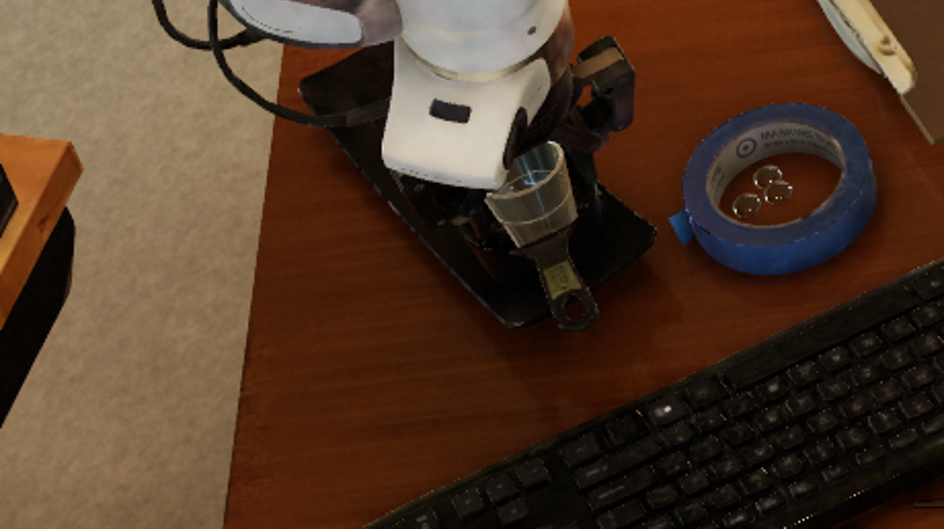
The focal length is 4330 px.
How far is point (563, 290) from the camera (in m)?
2.342
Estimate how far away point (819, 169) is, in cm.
246.3
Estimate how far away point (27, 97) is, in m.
3.779
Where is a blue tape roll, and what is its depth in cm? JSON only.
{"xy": [717, 163], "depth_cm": 245.2}
